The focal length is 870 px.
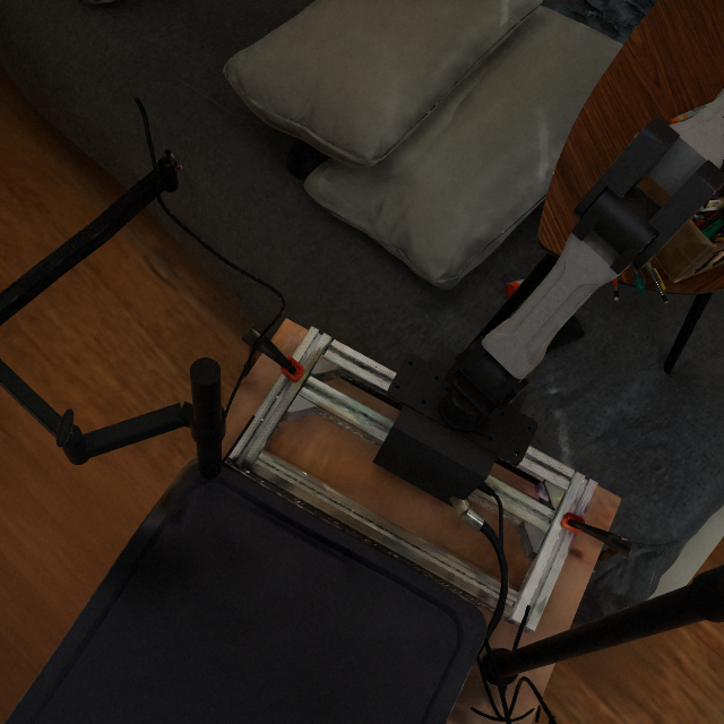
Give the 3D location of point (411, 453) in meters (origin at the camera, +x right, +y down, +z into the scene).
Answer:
(0.067, 0.124, 1.184)

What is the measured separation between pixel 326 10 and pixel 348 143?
1.005 ft

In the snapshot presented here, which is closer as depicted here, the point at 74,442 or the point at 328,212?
the point at 74,442

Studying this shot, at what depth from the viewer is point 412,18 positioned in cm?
170.9

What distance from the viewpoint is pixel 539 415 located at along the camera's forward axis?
166.9cm

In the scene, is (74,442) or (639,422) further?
(639,422)

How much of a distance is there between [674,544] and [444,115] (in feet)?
3.158

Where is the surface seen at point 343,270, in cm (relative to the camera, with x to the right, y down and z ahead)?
(-3.8, -18.7, 178.1)

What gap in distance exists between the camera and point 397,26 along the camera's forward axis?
1691mm

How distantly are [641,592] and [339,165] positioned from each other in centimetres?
100.7

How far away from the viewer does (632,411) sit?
5.672 ft

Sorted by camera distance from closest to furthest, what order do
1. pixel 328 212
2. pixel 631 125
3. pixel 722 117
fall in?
1. pixel 722 117
2. pixel 631 125
3. pixel 328 212

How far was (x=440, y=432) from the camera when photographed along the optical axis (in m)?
1.144

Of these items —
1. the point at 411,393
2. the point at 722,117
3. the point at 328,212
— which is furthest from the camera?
the point at 328,212

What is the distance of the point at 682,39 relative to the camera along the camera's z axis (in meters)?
1.480

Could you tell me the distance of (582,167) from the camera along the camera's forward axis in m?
1.343

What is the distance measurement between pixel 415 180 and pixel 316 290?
0.315 m

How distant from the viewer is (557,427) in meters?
1.668

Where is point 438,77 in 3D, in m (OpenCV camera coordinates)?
(0.147, -0.546, 1.669)

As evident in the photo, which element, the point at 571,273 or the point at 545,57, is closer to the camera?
the point at 571,273

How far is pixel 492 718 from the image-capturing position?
1.199 m

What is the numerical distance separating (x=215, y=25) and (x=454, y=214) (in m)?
0.750

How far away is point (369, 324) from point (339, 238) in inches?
7.33
